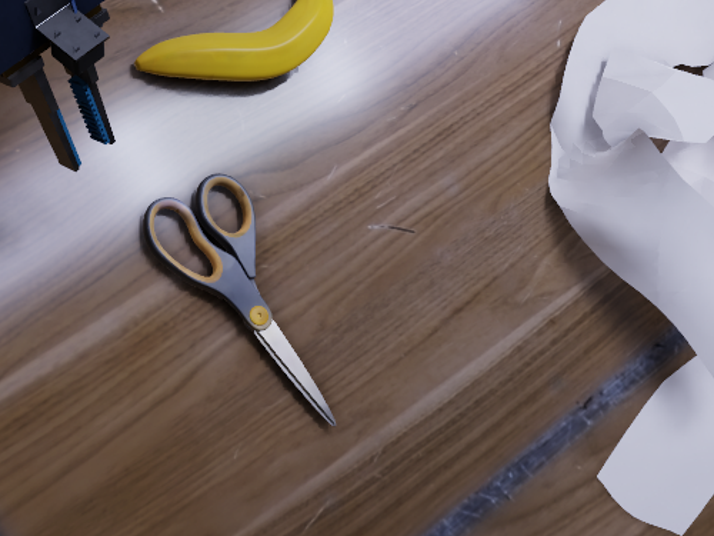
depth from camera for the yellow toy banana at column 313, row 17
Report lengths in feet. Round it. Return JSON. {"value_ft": 4}
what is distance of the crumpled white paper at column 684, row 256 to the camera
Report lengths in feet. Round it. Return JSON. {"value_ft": 4}
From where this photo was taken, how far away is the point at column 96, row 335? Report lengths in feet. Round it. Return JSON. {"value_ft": 4}
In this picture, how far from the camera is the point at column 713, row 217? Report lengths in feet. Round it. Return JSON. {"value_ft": 4}
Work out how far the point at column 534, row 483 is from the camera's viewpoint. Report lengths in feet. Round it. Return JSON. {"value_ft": 4}
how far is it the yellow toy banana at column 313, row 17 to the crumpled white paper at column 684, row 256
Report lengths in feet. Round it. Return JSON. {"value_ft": 1}
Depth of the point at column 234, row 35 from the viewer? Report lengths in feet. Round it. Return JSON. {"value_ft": 4}
